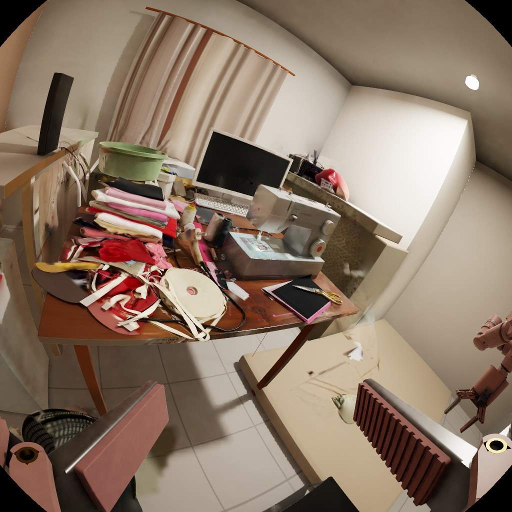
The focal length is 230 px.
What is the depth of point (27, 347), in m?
0.543
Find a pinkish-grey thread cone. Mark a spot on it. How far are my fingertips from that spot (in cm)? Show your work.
Where the fingertips would meet: at (261, 394), depth: about 9.2 cm
Pinkish-grey thread cone: at (210, 231), depth: about 84.6 cm
Forward = object depth - fingertip depth = 84.6 - 9.2 = 75.4 cm
Right of the fingertips: about -17.3 cm
Down from the fingertips: about -15.7 cm
Distance = sqrt(forward^2 + right^2 + down^2) = sqrt(75.4^2 + (-17.3)^2 + (-15.7)^2) = 78.9 cm
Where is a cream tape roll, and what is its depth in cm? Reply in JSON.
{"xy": [198, 309], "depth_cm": 52.2}
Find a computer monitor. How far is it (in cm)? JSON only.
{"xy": [239, 171], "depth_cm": 119.1}
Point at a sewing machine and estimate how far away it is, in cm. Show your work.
Location: (293, 212)
Edges: (264, 279), (294, 194)
Size in pixels = sqrt((294 - 264)^2 + (279 - 194)^2) = 90 px
True size: about 31.0 cm
Distance from the camera = focal length * true size / size in pixels = 230 * 31.0 / 90 = 79.2 cm
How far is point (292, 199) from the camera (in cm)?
71.2
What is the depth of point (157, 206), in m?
0.621
